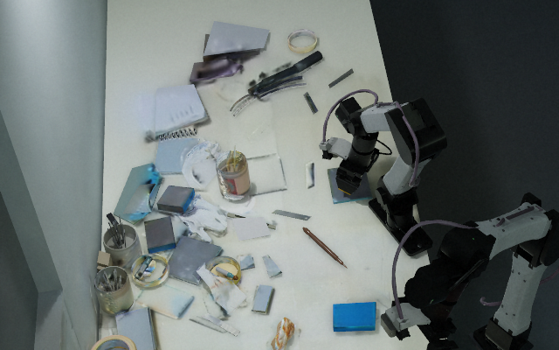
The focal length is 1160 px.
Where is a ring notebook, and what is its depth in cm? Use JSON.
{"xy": [177, 102], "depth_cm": 319.9}
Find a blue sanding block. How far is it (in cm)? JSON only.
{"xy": [344, 312], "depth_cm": 265.1}
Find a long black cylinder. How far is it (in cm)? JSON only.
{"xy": [312, 57], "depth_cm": 326.1}
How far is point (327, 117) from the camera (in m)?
2.867
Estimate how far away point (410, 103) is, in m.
2.546
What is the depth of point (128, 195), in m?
2.981
